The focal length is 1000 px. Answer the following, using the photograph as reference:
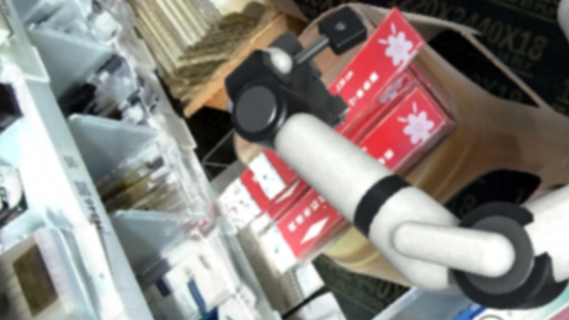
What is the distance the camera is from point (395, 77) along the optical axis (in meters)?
1.205

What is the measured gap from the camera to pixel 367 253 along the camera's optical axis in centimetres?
129.3

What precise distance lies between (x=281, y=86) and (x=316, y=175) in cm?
10.3

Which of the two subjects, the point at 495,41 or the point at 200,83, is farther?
the point at 200,83

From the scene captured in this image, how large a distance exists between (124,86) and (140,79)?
0.039m

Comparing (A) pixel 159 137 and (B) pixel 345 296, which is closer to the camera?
(A) pixel 159 137

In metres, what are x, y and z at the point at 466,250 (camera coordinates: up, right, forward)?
(-0.073, 0.145, 0.805)

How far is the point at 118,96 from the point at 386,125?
0.582m

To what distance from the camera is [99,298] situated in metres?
1.267

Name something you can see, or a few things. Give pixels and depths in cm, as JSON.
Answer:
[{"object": "red box", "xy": [392, 58], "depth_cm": 120.2}]

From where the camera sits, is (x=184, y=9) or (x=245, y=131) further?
(x=184, y=9)

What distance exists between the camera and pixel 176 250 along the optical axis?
5.114ft

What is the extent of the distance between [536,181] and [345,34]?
65.0cm

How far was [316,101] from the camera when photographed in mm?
1122

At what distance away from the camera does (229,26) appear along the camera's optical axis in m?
1.792

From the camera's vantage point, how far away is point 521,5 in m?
1.670

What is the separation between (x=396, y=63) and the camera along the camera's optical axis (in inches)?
47.17

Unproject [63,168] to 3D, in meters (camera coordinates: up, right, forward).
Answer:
(-0.011, -0.296, 1.333)
